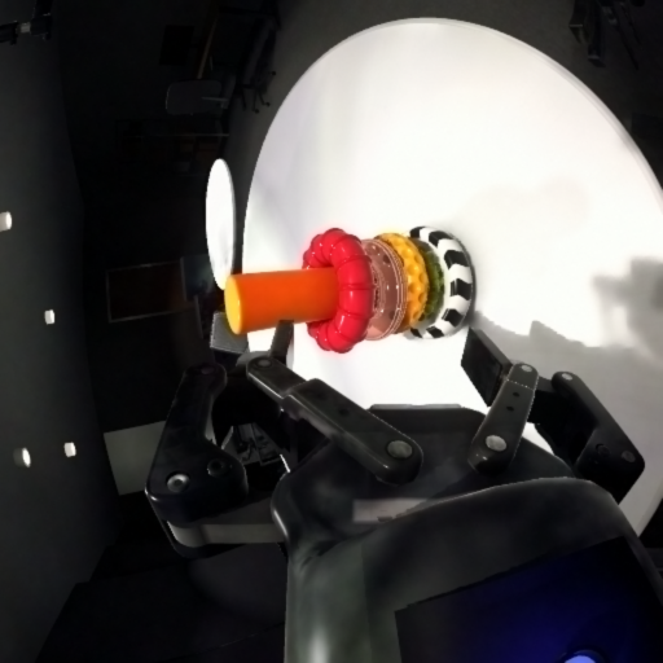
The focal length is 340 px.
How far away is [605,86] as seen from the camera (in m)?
0.71

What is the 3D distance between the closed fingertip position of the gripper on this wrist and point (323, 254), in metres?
0.10

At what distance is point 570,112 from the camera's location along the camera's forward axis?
0.532 ft

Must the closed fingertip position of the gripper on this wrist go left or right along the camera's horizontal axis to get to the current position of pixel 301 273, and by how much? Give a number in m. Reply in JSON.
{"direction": "left", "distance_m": 0.045}

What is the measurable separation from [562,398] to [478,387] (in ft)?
0.14

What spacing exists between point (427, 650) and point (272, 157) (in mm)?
696

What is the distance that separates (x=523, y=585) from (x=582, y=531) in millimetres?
14

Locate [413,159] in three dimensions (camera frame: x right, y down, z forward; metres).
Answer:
(0.082, -0.171, 0.305)

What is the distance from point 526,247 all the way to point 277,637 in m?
1.87

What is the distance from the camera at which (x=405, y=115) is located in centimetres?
29.8

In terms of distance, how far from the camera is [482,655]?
2.1cm

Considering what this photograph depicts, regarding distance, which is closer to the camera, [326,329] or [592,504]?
[592,504]

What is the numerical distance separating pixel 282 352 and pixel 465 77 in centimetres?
28.6

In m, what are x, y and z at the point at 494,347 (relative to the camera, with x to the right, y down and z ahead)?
(0.072, 0.007, 0.140)

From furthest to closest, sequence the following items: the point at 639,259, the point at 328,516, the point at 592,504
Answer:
the point at 639,259 > the point at 328,516 > the point at 592,504

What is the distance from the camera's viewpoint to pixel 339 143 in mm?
405

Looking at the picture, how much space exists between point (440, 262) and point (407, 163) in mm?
121

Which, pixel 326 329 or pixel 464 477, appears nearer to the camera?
pixel 464 477

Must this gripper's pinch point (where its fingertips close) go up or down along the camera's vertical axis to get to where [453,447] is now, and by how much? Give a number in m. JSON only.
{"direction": "down", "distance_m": 0.031}

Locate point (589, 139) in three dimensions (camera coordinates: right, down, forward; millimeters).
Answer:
(173, -129, 157)

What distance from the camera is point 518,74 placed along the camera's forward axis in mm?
184

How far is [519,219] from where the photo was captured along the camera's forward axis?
8.81 inches

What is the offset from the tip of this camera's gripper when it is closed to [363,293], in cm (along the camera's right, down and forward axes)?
(-0.4, -2.5, 4.8)

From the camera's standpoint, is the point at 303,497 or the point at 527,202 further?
the point at 527,202

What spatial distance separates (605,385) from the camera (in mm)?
182

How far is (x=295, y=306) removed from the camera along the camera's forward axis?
225mm

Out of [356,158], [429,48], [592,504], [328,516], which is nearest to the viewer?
[592,504]
